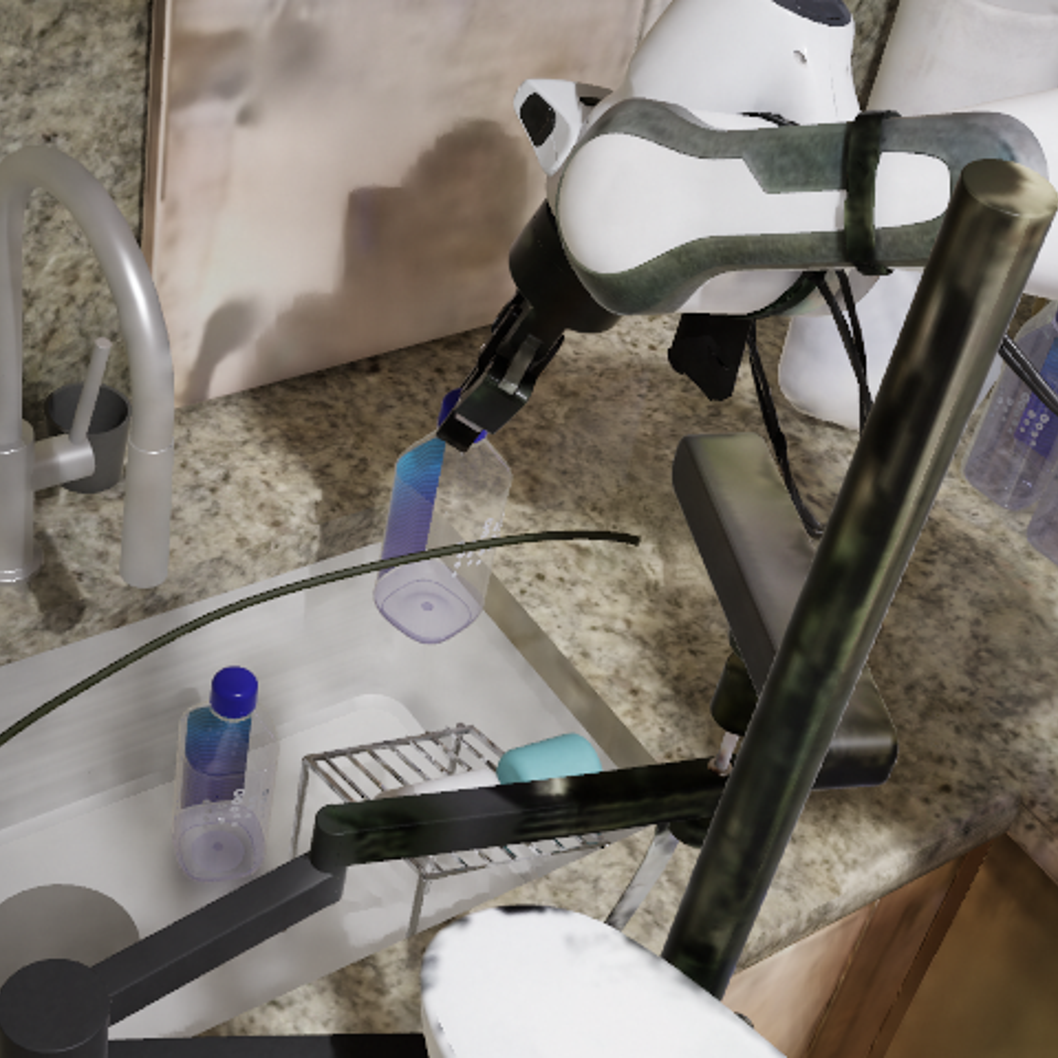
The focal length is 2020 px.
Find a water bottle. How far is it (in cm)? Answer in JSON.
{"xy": [241, 785], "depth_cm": 135.4}
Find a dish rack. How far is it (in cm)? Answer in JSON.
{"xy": [351, 752], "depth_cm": 129.9}
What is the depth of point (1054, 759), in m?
1.371
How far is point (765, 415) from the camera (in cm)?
126.5
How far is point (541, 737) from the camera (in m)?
1.424
